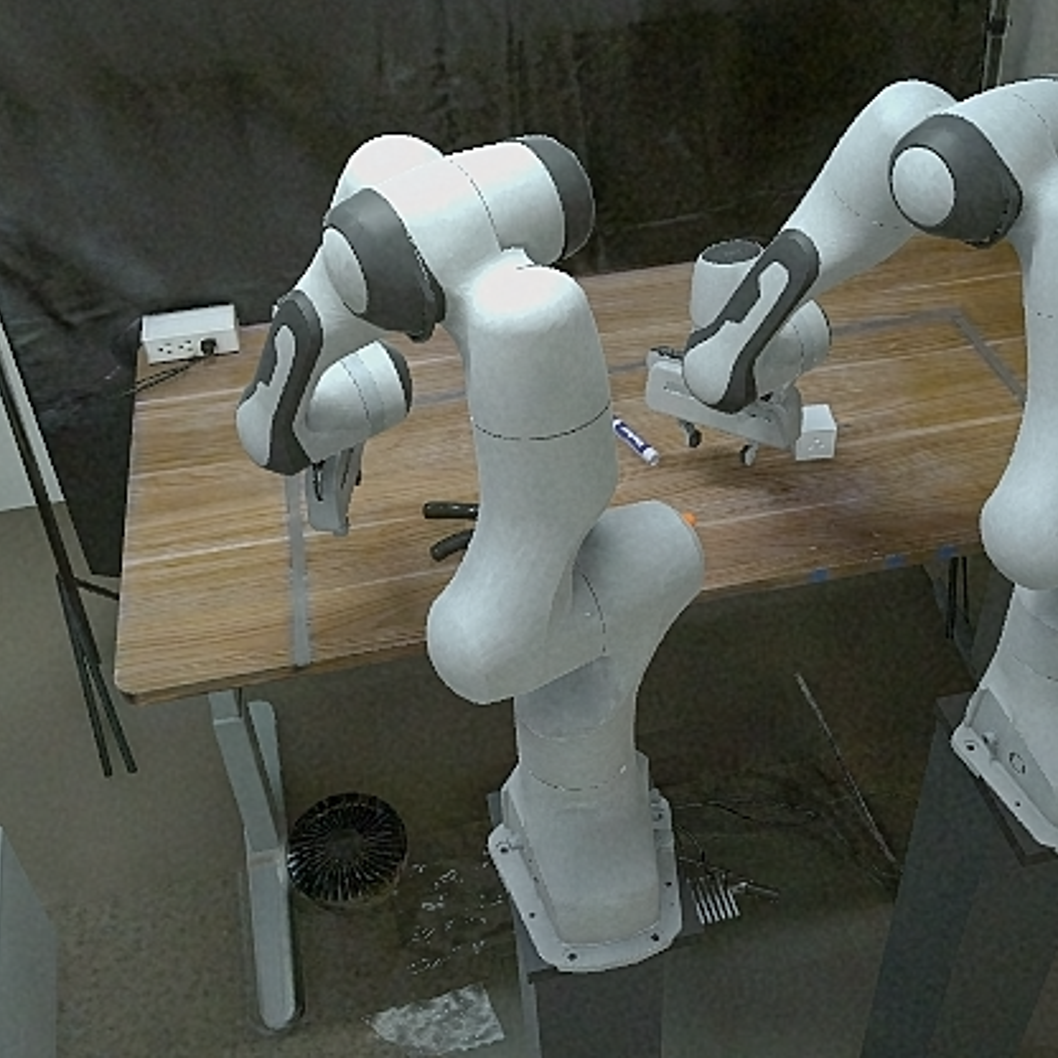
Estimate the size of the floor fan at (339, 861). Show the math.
Real span ≈ 21.3 cm
Edge pixels: (304, 897), (392, 809)
Span in the image = sqrt((392 - 304)^2 + (897 - 809)^2) = 124 px
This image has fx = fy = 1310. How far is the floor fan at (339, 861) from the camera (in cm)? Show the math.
Distance = focal length * real span / span in the image = 1310 * 21.3 / 124 = 225.0 cm
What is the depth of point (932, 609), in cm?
275.2
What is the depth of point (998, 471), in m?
1.758
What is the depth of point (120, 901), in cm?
227.7
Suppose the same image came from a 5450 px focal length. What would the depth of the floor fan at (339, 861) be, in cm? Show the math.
Distance = focal length * real span / span in the image = 5450 * 21.3 / 124 = 936.2 cm
